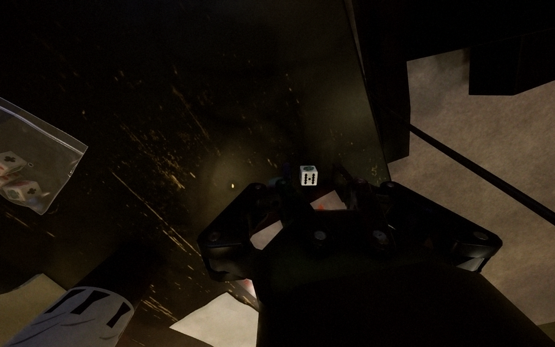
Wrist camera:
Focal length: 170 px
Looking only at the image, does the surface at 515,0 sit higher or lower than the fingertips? higher
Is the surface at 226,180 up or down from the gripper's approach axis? down
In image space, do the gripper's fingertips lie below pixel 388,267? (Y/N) N
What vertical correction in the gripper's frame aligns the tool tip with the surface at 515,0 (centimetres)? up: 14.1
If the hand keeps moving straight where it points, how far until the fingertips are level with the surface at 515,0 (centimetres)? 4.2
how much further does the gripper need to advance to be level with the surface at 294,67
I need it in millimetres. 13
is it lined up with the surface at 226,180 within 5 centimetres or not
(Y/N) N
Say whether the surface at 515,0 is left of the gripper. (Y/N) N
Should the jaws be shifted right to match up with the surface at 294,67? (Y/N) N
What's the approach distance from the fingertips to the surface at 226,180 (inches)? 0.5
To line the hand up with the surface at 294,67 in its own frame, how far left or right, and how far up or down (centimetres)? left: 1.9 / up: 9.0
